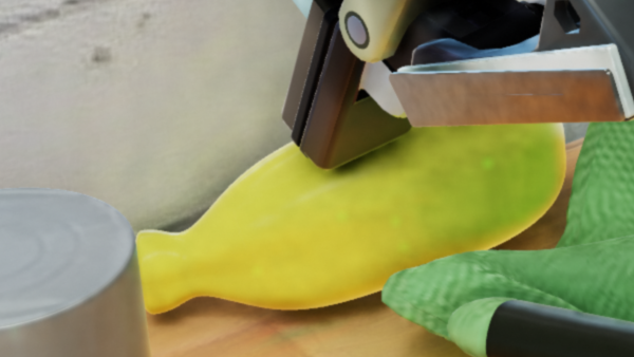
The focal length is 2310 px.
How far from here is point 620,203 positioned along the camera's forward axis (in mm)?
451

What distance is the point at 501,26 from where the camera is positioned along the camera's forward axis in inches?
14.72

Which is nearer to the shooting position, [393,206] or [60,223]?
[60,223]

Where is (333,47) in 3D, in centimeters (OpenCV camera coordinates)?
(0.3, -2.3, 39.8)

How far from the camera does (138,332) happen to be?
343mm

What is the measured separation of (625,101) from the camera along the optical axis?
1.076ft

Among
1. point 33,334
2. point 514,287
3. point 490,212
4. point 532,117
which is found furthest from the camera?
point 490,212

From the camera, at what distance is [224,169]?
449 mm

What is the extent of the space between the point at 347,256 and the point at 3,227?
3.65 inches

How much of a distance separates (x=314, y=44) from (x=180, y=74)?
0.04 meters

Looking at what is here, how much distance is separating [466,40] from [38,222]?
75 millimetres

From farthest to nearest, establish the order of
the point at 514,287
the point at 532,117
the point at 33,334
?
the point at 514,287, the point at 532,117, the point at 33,334

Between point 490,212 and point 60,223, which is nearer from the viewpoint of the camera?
point 60,223

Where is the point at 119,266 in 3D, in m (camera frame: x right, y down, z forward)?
(-0.029, 0.013, 0.336)

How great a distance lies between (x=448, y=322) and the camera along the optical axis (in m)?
0.40

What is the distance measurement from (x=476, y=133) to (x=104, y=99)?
0.231ft

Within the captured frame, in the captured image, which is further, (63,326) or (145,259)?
(145,259)

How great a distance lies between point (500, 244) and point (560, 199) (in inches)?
0.85

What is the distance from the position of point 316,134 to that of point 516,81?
74 millimetres

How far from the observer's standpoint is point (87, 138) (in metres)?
0.43

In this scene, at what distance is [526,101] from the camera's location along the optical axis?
347 mm

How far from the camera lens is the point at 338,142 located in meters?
0.41

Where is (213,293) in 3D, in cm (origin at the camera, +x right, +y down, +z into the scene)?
(-1.9, 2.2, 43.5)
